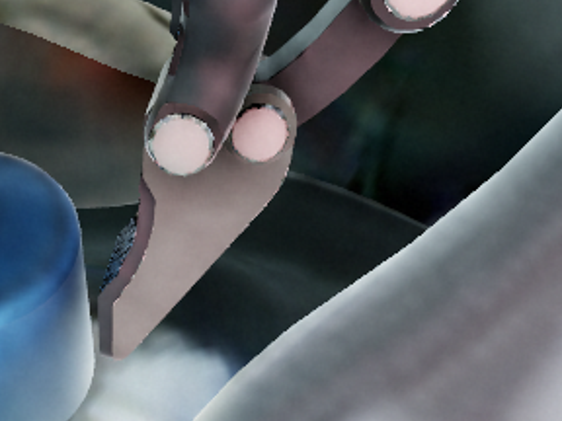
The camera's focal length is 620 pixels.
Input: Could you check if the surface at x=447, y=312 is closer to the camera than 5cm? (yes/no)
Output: no
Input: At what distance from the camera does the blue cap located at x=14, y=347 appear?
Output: Estimated at 9.9cm.
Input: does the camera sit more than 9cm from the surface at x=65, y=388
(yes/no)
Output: yes
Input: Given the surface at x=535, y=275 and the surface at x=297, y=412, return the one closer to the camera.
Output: Should be the surface at x=535, y=275.
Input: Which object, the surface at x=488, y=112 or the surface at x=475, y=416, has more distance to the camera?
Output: The surface at x=488, y=112 is deeper.
